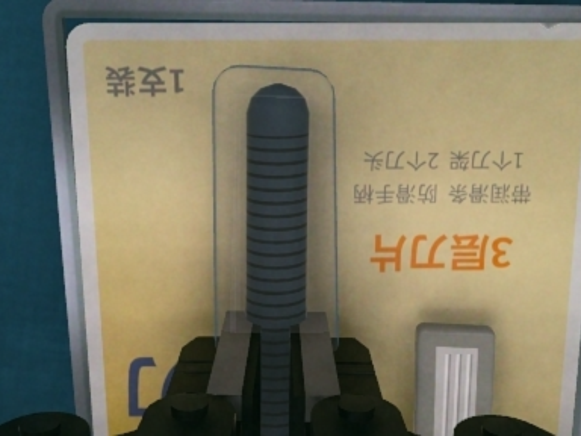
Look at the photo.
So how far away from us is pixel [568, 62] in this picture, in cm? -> Maybe 14.6 cm.
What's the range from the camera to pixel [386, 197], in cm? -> Estimated at 15.1 cm.
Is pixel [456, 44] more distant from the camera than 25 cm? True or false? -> False.
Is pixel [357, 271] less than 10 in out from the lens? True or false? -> True.
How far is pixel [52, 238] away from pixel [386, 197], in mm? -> Just about 104 mm.
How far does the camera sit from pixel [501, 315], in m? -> Close to 0.157 m.
